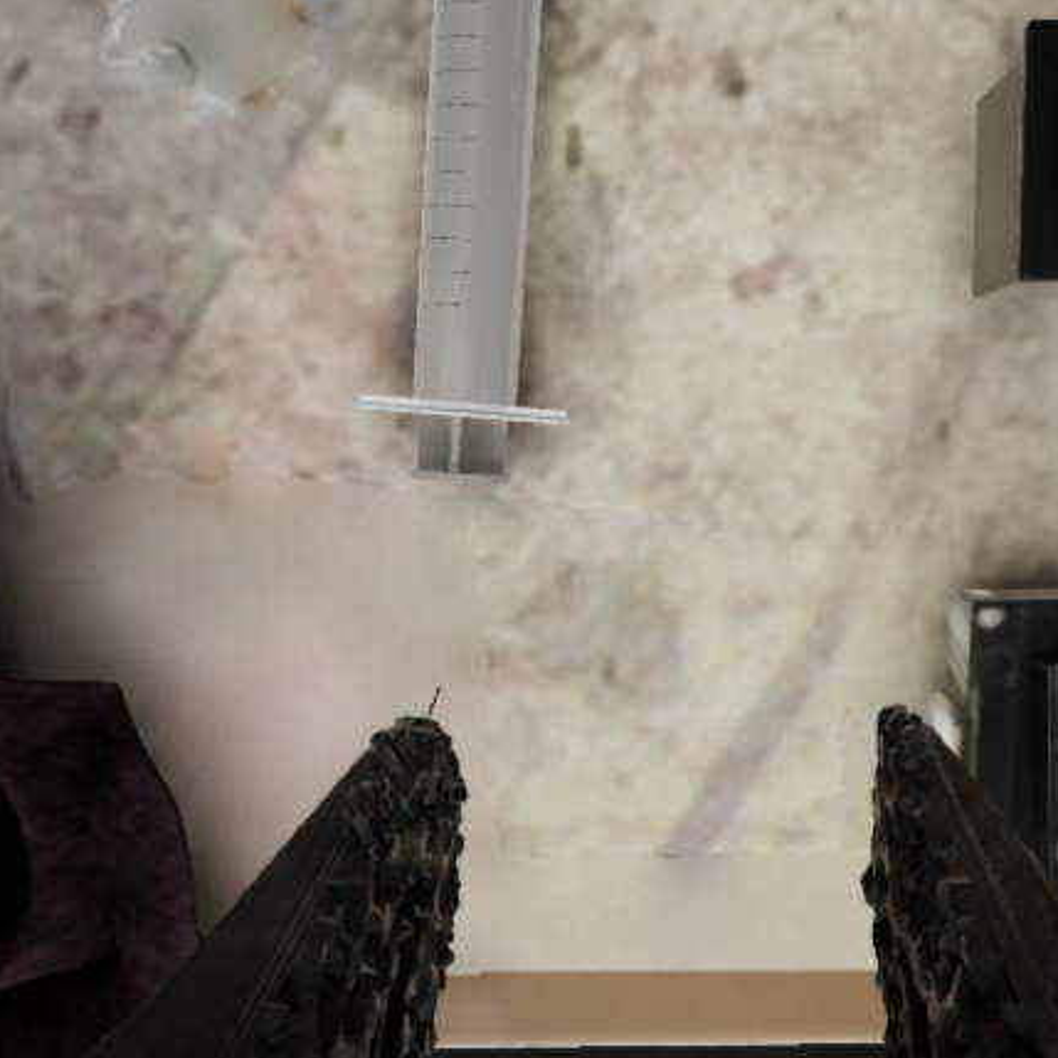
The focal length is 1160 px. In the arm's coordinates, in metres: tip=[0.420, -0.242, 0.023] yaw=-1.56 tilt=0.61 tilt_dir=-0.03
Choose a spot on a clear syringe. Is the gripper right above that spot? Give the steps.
Clear syringe: pixel (467, 156)
Spot straight below the gripper: (658, 615)
Error right in the image ≈ -0.026 m
Error up in the image ≈ 0.067 m
Image right, in the arm's axes = (cos(yaw), sin(yaw)) = (cos(-1.56), sin(-1.56)) = (0.011, -1.000)
Image up, in the arm's axes = (-sin(yaw), cos(yaw)) = (1.000, 0.011)
Move = error right × image right + error up × image up = -0.026 × (0.011, -1.000) + 0.067 × (1.000, 0.011) = (0.067, 0.027) m
Target = tip + move = (0.420, -0.242) + (0.067, 0.027) = (0.487, -0.215) m
Distance to move = √(0.067² + 0.027²) = 0.072 m
Lined up (within 0.02 m)? 0.072 ≥ 0.02, so no
